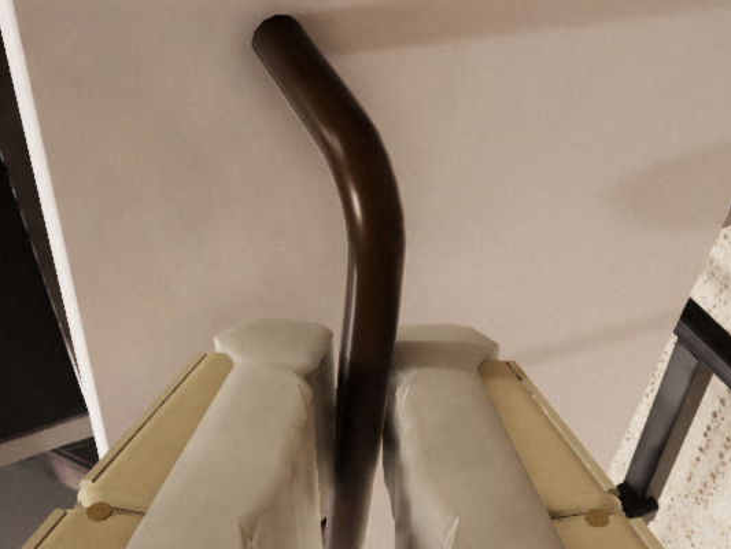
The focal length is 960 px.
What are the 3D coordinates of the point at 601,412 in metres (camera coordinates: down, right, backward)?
(0.036, 0.061, -0.247)

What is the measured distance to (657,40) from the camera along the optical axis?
0.15 metres

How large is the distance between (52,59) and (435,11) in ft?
0.17

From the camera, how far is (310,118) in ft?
0.36

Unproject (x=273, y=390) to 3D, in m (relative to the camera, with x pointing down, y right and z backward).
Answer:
(0.014, -0.011, -0.115)

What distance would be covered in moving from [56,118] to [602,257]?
0.12 meters

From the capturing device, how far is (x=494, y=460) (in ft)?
0.34

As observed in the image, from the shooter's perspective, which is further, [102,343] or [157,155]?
[102,343]

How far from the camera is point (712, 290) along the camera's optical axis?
1050 millimetres

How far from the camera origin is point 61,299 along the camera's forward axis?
44.0 centimetres

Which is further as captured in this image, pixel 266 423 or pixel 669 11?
pixel 669 11

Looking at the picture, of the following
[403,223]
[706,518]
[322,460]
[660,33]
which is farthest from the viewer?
[706,518]

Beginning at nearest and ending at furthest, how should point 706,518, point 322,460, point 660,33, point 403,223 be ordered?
1. point 403,223
2. point 322,460
3. point 660,33
4. point 706,518

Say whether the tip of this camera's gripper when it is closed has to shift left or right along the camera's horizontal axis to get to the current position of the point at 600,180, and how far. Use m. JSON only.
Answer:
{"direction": "right", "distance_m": 0.044}

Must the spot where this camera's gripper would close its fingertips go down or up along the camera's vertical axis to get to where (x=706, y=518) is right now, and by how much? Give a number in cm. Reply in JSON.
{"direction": "down", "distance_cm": 29.2}

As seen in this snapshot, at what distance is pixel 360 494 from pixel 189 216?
4.8 centimetres

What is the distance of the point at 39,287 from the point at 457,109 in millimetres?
411

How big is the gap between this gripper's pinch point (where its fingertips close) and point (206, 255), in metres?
0.03

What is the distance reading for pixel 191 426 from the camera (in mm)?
112

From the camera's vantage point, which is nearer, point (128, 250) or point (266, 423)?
point (266, 423)

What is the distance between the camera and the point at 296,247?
0.15m

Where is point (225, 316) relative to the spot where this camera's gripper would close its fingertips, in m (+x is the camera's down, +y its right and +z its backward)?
(-0.002, -0.022, -0.012)

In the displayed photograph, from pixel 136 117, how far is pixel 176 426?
1.52 inches

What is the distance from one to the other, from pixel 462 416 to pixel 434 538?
1.7 cm

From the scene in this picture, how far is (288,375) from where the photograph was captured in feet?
0.39

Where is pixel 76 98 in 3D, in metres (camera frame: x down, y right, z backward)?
(-0.021, -0.034, -0.114)

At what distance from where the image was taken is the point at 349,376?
0.12 metres
